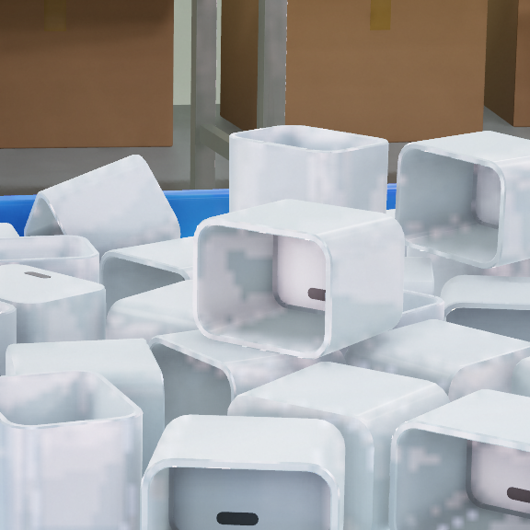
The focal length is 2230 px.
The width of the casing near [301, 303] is 49 mm.
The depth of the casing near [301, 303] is 538 mm.
